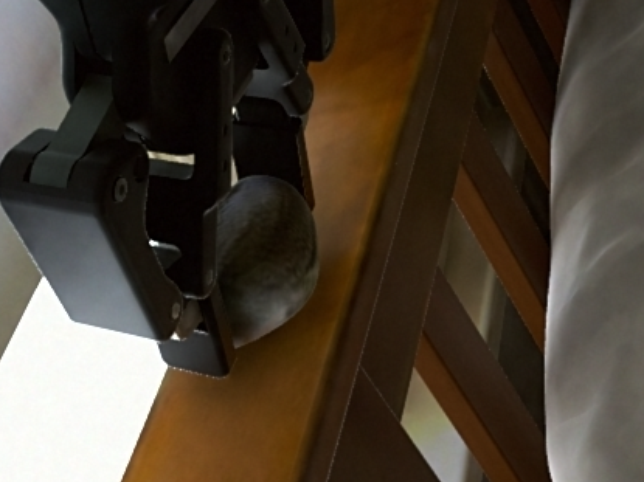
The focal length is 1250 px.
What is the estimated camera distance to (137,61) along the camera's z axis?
10.55 inches

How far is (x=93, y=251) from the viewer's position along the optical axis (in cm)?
26.9

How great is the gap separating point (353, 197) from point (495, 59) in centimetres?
23.8

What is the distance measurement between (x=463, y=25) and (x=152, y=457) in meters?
0.28

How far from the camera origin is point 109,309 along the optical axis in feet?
0.95

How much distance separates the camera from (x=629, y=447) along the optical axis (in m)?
0.45

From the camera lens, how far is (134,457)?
358mm

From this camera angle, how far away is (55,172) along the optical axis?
0.849ft

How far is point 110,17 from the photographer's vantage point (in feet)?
0.86

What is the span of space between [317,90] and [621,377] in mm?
155

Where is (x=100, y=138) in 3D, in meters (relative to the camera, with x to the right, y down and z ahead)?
(-0.048, -0.022, 0.268)

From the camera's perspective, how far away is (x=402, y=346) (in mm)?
432

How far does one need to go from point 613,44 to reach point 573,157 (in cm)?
7.3

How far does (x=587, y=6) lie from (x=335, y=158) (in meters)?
0.30

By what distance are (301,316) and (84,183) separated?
0.13 meters

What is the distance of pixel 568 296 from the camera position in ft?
1.71

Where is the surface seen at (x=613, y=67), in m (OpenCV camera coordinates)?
(0.137, -0.082, 0.608)

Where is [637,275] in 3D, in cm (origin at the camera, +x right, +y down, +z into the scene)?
(12.0, 1.3, 48.7)
